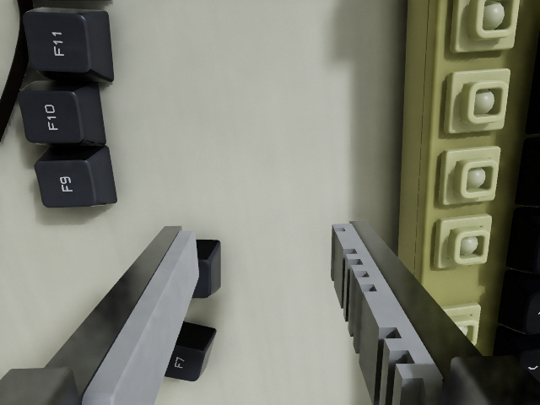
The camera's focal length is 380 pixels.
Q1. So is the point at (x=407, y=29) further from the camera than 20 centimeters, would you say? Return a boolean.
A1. False

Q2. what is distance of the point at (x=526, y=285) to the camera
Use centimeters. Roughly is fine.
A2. 10 centimeters from the camera.

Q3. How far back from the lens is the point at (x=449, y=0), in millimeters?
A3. Depth: 86 millimeters.

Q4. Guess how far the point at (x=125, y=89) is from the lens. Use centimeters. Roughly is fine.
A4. 11 centimeters or so.

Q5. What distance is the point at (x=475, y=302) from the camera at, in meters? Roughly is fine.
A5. 0.11 meters, roughly.

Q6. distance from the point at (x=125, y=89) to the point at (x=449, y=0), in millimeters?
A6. I get 86 millimeters.

